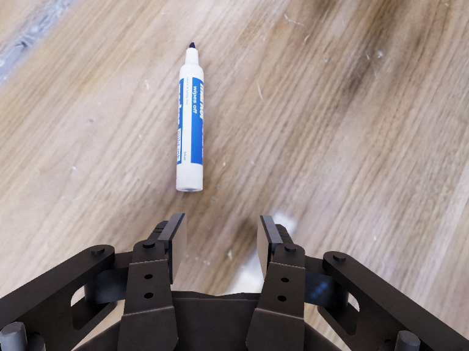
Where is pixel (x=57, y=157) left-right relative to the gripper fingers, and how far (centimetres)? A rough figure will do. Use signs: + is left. 12
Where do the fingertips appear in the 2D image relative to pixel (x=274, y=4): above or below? below
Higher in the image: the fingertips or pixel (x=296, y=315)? the fingertips
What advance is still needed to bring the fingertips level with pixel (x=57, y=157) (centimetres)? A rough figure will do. 6
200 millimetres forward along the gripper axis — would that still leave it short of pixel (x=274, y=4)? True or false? false
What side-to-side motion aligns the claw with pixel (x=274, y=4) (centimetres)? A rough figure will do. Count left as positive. -4
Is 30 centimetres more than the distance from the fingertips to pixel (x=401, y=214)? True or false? true
